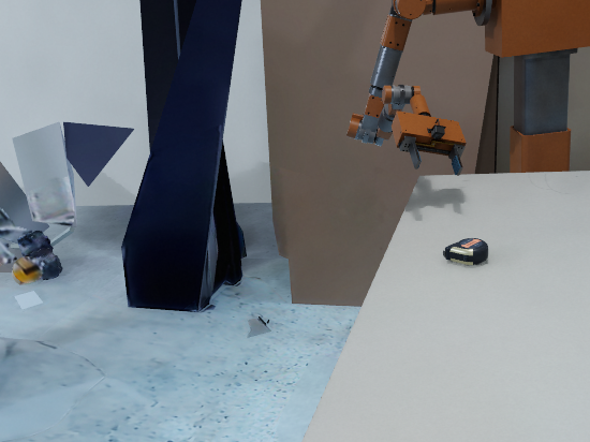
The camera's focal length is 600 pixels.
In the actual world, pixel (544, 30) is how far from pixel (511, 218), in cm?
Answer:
About 58 cm.
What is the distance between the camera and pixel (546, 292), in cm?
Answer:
About 99 cm.
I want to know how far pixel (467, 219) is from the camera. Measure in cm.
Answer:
About 133 cm.
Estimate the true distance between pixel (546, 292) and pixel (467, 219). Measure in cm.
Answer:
About 36 cm.
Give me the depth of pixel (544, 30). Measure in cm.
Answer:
About 155 cm.
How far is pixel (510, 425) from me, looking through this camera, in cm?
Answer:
About 71 cm.
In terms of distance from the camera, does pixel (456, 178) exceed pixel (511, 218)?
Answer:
Yes.
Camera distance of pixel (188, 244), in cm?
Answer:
About 278 cm.
